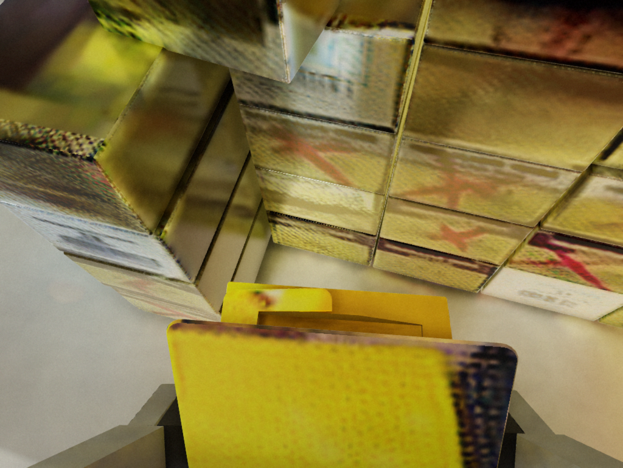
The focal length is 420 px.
Depth of the yellow-brown box at (228, 227) from the viewer?
The camera is 0.144 meters from the yellow-brown box at (228, 227).
Please tell me the depth of the spot at pixel (65, 236) as seen from the camera.
That's 0.120 meters.
Tell which is farther away: the spot at pixel (487, 207) or the spot at pixel (243, 253).
The spot at pixel (243, 253), it's more distant.
closest to cam between the spot at pixel (255, 278) and the spot at pixel (512, 192)?
Should be the spot at pixel (512, 192).
distance the yellow-brown box at (228, 227) and the spot at pixel (222, 95)
About 0.044 meters.
I want to know how far the spot at pixel (319, 131) is from the camera.
Roughly 0.122 meters.
How far are the spot at pixel (243, 253) and the spot at pixel (255, 278) from each other?
About 0.027 meters, straight-line.
